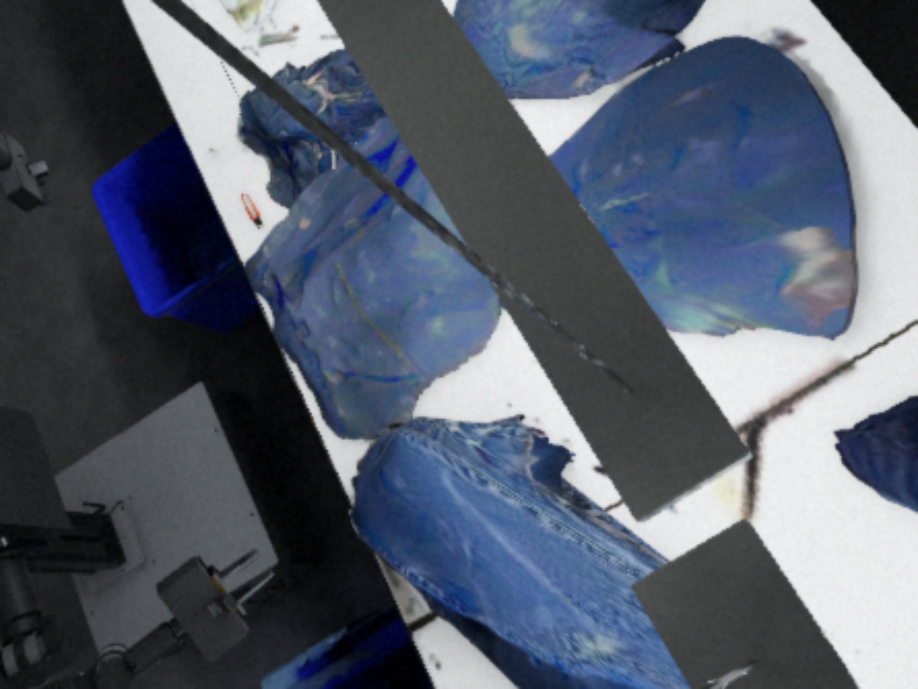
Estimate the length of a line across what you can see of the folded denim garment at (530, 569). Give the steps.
True span ≈ 23.4 cm
Opposite edges: (494, 631), (563, 514)
Apparent span = sqrt((563 - 494)^2 + (631 - 514)^2) = 136 px
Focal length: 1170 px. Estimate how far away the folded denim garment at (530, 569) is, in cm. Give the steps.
Depth = focal length * true span / apparent span = 1170 * 23.4 / 136 = 201.3 cm
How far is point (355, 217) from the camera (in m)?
2.53
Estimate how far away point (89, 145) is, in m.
4.03
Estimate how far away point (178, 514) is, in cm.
310.5
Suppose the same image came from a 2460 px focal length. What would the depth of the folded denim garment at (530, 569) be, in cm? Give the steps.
Depth = focal length * true span / apparent span = 2460 * 23.4 / 136 = 423.3 cm
